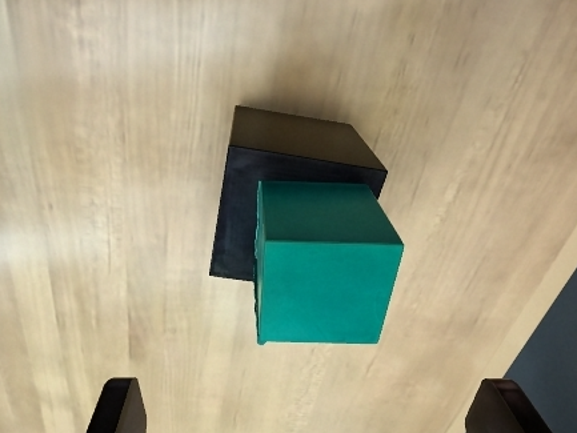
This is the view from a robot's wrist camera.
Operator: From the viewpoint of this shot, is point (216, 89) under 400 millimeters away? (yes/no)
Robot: Yes
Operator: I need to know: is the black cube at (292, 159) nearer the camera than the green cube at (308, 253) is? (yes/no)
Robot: No
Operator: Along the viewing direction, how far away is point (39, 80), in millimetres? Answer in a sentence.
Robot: In this image, the depth of point (39, 80) is roughly 191 millimeters.
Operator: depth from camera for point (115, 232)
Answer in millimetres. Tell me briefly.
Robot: From the lens, point (115, 232) is about 240 millimeters away.
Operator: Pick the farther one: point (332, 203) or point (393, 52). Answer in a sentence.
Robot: Of point (332, 203) and point (393, 52), the one with the larger depth is point (393, 52).
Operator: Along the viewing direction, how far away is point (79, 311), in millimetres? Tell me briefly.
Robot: The photo places point (79, 311) at a depth of 270 millimeters.
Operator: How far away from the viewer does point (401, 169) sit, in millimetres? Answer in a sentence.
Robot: From the viewpoint of this photo, point (401, 169) is 236 millimeters away.
